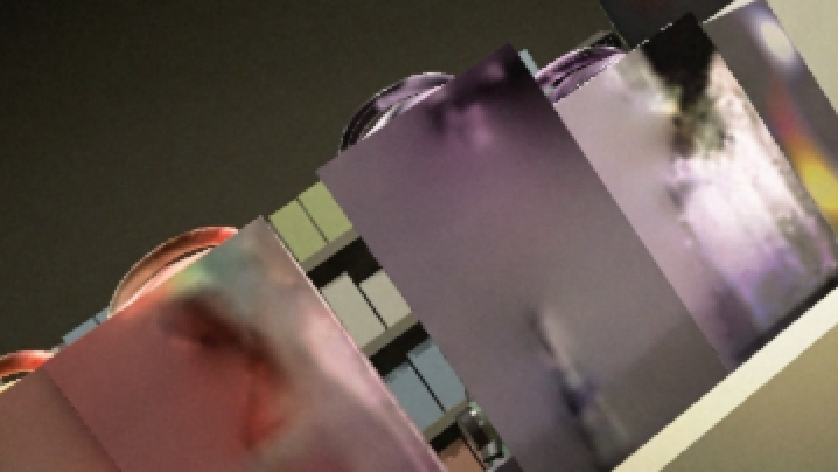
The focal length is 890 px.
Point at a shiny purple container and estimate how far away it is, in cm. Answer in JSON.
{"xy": [727, 167], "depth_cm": 41.3}
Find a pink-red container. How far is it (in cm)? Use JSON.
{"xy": [302, 461], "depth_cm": 37.2}
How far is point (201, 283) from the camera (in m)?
0.367
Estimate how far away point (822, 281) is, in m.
0.421
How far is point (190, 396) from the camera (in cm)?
36.4
